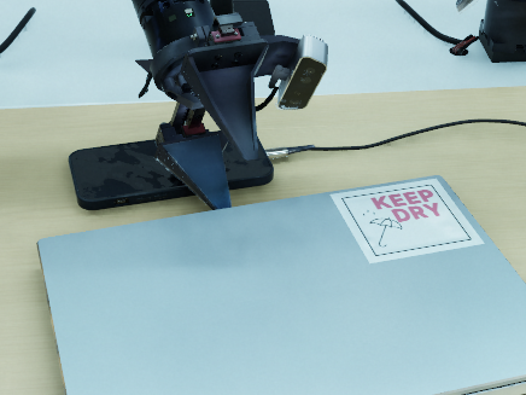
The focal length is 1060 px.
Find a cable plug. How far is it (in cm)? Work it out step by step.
Position in the image: (276, 154)
Edge pixels: (266, 153), (314, 146)
Span in the image = sqrt((314 - 266)^2 + (153 - 146)^2) = 49 px
Real span ≈ 4.3 cm
Depth = focal length * real span / span in the image = 1060 * 4.3 / 49 = 93.0 cm
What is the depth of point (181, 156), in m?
0.83
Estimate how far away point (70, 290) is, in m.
0.73
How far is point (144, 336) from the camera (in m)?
0.69
